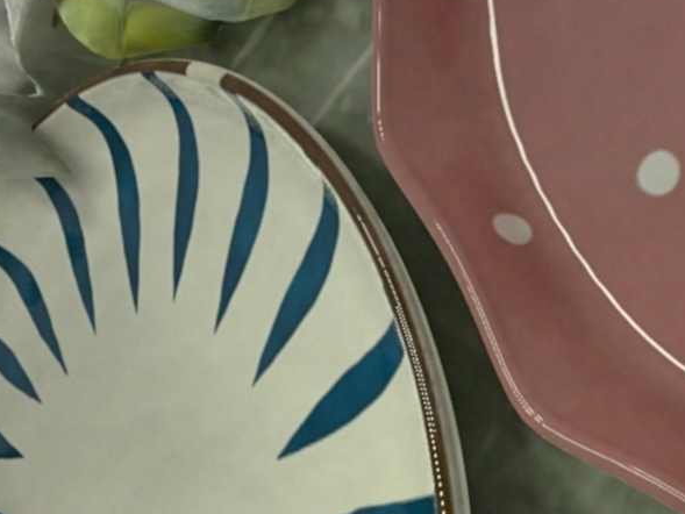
Where along the depth axis is the spot at <611, 159>, counting from the camera?
13.3 centimetres
The spot at <130, 387> and the spot at <402, 482>: which is further from the camera?
the spot at <130, 387>
Now find how far the spot at <402, 482> is from the spot at <325, 90>.
8.1 centimetres
I want the one farther from the camera, the spot at <123, 435> or the spot at <455, 212>.
the spot at <123, 435>
What's the z-distance of the spot at <301, 62> from the camera?
20.0 centimetres
distance from camera to the spot at <325, 90>?
19.4 centimetres
